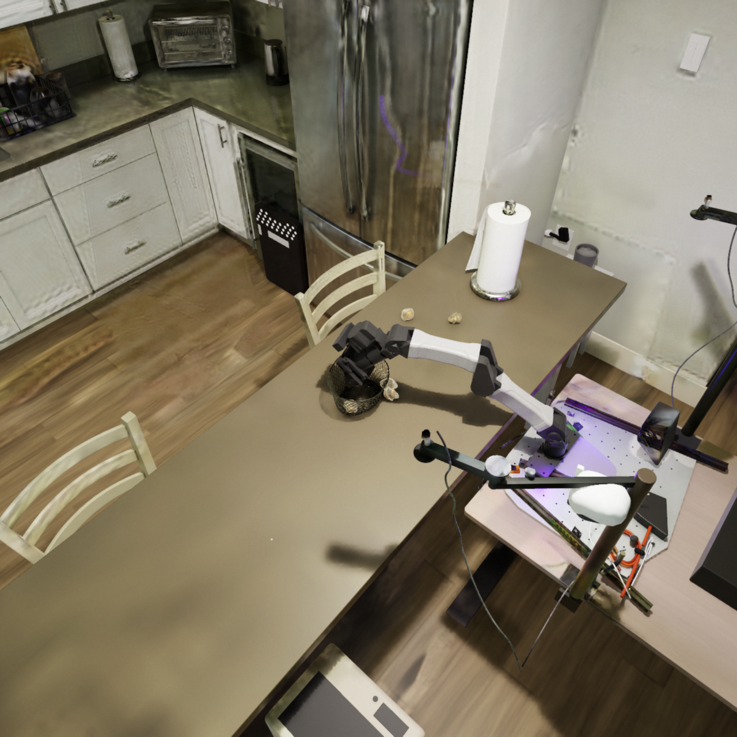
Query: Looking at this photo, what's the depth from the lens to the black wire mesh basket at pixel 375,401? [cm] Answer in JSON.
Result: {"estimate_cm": 177}
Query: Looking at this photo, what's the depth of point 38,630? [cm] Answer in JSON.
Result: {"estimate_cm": 133}
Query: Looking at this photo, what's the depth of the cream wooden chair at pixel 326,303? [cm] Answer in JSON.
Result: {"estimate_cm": 222}
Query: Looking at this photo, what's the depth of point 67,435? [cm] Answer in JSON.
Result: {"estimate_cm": 283}
